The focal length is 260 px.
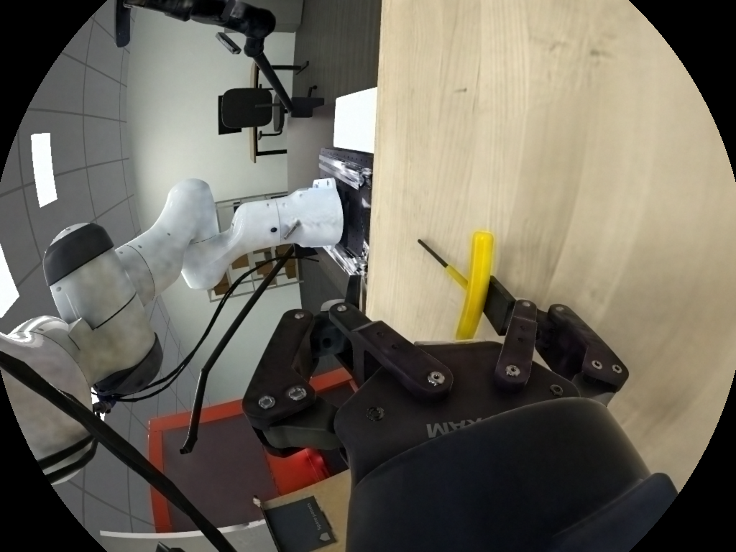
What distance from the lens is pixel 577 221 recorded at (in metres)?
0.115

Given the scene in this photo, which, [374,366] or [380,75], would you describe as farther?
[380,75]

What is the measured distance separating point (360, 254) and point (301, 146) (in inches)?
26.82

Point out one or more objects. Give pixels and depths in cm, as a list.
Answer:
- small yellow hex key (466, 330): 15.9 cm

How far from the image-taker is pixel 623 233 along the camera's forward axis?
3.54 inches

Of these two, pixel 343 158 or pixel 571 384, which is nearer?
pixel 571 384

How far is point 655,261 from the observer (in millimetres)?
74

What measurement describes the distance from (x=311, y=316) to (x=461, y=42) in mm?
226

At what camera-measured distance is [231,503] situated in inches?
33.65

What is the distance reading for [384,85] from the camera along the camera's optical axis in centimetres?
23.7

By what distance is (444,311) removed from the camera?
0.241m

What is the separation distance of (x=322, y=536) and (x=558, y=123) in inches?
32.48

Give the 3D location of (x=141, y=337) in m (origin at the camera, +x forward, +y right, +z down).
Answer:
(0.218, -0.263, 0.071)

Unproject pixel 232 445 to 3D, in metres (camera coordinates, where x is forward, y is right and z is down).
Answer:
(1.166, -0.796, 0.998)

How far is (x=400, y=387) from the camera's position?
0.076m

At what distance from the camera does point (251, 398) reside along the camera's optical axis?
0.067 meters

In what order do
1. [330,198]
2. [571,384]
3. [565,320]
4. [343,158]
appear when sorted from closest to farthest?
1. [571,384]
2. [565,320]
3. [330,198]
4. [343,158]

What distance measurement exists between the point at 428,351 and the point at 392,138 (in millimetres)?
237
